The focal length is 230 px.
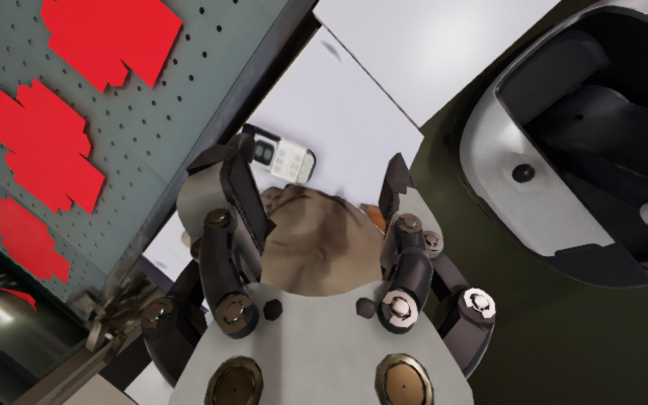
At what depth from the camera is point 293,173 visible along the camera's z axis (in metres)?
0.269

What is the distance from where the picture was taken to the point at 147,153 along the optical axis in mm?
310

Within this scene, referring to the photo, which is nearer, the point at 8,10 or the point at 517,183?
the point at 8,10

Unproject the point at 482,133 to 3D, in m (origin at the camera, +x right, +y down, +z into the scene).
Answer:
(0.423, -0.185, 0.606)

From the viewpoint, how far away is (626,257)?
23.42 inches

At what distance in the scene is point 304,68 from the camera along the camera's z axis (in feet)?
0.790

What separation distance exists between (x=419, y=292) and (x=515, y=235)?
2.787 feet

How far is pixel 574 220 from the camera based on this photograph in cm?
59.1

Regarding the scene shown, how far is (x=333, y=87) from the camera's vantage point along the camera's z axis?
241 millimetres

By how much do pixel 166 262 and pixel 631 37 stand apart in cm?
106.5

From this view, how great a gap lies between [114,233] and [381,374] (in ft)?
1.552

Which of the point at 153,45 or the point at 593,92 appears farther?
the point at 593,92

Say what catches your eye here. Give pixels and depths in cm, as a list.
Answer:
- small white keypad phone (268, 149): 26.5 cm
- flat red cutout (100, 42): 27.1 cm

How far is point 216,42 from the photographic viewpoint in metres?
0.248

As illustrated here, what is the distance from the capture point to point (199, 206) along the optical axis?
82 mm

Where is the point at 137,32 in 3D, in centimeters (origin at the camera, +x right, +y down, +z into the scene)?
(-21.2, -19.3, 25.8)

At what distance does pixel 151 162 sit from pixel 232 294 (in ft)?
1.114

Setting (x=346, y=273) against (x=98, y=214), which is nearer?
(x=346, y=273)
